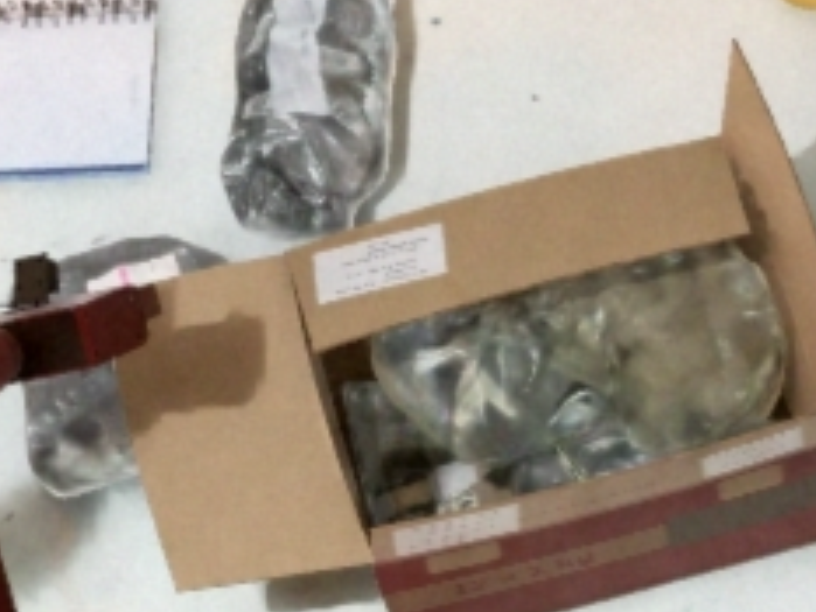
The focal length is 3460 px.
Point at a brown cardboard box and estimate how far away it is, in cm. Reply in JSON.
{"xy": [239, 382], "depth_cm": 255.3}
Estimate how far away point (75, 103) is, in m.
2.879
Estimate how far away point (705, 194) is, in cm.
256.6
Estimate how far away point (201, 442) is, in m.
2.525
